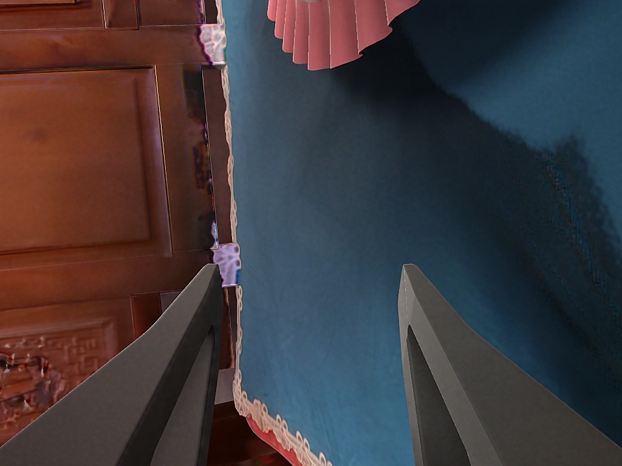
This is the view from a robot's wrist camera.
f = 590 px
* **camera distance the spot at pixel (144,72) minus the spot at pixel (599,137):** 42 cm
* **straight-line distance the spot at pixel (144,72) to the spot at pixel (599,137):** 53 cm
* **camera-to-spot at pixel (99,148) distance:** 63 cm
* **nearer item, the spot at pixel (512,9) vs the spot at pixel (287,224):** The spot at pixel (512,9)
